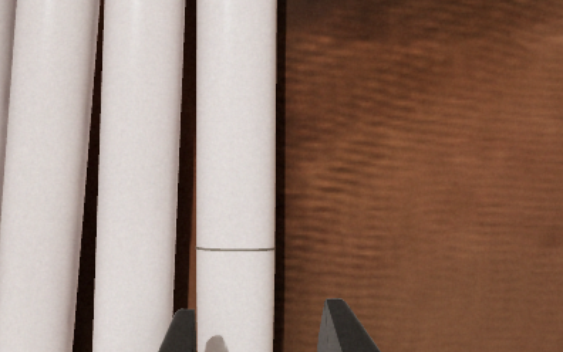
the surface at (246, 39) camera range - 13.5 centimetres
the surface at (105, 78) camera depth - 13.4 centimetres
camera-to-surface at (206, 102) distance - 13.5 centimetres
estimated 3D distance, the surface at (107, 112) to the surface at (105, 78) - 0.7 centimetres
viewer distance to the surface at (107, 112) - 13.3 centimetres
the surface at (265, 266) camera depth - 13.5 centimetres
depth to the surface at (149, 189) - 13.2 centimetres
